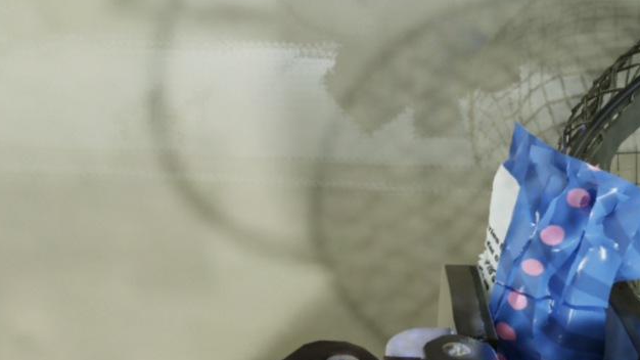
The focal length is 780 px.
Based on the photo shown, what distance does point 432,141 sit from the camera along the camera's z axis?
320mm

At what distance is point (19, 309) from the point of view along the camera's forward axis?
1.172 feet

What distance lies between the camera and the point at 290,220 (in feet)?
1.098

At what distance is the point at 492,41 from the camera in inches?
12.07

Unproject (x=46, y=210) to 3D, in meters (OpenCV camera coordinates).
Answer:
(-0.116, 0.013, 0.343)

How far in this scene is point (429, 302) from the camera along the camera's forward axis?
34.0 cm

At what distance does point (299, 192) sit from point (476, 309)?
0.196m

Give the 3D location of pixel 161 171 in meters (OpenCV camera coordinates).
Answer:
(-0.066, -0.003, 0.333)

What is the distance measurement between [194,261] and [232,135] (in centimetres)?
5.9

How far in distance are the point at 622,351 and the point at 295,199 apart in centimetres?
20.5

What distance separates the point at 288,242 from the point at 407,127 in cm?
7.2

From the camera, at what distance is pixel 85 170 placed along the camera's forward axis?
1.103 ft

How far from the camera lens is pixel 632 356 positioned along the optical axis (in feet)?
0.433

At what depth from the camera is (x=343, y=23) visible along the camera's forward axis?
31.0 cm

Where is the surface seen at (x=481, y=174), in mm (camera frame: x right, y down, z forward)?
(67, -2, 322)

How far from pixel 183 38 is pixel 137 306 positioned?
120mm

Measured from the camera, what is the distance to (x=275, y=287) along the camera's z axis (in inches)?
13.55
